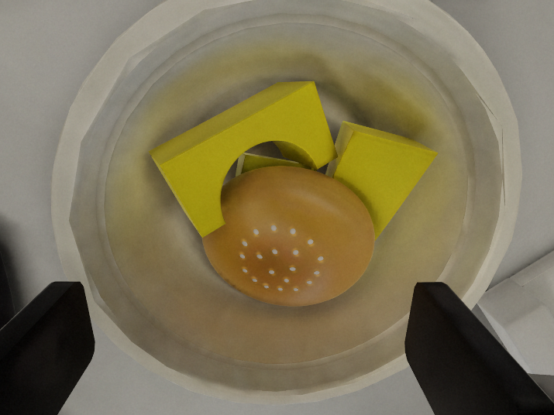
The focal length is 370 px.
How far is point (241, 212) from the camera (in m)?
0.14
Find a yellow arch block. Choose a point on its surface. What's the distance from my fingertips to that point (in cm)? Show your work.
Where the fingertips would meet: at (248, 293), depth ≈ 9.8 cm
Yellow arch block: at (239, 125), depth ≈ 11.9 cm
Forward = object depth - fingertip depth = 11.9 - 9.8 = 2.1 cm
Right of the fingertips ≈ -0.4 cm
Down from the fingertips ≈ -5.1 cm
Straight-line distance = √(forward² + right² + down²) = √(2.1² + (-0.4)² + (-5.1)²) = 5.5 cm
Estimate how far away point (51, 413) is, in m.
0.07
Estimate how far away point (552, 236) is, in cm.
20.1
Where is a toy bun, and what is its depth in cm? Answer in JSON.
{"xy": [311, 238], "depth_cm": 13.8}
